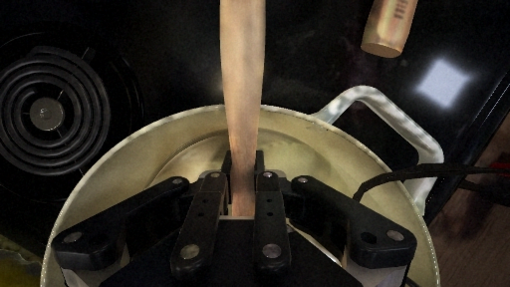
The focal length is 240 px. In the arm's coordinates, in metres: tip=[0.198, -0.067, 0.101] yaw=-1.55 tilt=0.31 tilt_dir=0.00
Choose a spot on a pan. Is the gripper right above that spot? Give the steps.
Pan: at (399, 17)
Where the gripper would land: (246, 156)
Offset right in the picture ≈ 0.126 m
Offset up in the picture ≈ 0.116 m
Picture right, in the arm's axes = (cos(yaw), sin(yaw)) = (cos(-1.55), sin(-1.55)) = (0.021, -1.000)
Picture up, in the arm's axes = (-sin(yaw), cos(yaw)) = (1.000, 0.021)
Move = offset right × picture right + offset up × picture up = 0.126 × (0.021, -1.000) + 0.116 × (1.000, 0.021) = (0.119, -0.124) m
Target = tip + move = (0.198, -0.067) + (0.119, -0.124) = (0.317, -0.191) m
Distance to move = √(0.119² + (-0.124)²) = 0.172 m
Lined up (within 0.02 m)? 0.172 ≥ 0.02, so no
